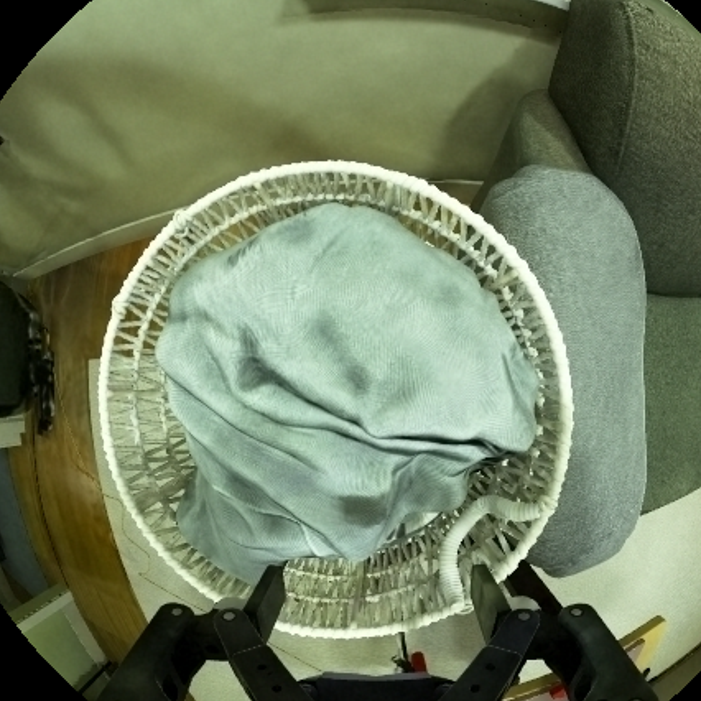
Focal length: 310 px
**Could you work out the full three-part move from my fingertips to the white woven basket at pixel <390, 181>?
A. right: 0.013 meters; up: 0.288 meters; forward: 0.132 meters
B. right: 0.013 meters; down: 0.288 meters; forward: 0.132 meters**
A.

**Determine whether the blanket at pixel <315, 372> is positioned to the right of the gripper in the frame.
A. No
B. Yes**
A.

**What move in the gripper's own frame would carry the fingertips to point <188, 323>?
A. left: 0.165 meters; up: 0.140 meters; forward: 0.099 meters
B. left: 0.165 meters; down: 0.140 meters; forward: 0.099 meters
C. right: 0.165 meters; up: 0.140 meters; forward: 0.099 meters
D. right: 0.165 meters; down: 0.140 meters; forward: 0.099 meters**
A.

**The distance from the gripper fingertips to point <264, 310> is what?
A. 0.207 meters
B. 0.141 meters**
A.

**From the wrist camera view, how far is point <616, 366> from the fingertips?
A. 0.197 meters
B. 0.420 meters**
B.

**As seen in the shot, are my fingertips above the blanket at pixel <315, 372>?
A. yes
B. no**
B.

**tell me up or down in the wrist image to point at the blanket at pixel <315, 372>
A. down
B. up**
B.

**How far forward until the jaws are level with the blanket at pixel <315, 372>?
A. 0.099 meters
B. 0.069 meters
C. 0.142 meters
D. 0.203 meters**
A.

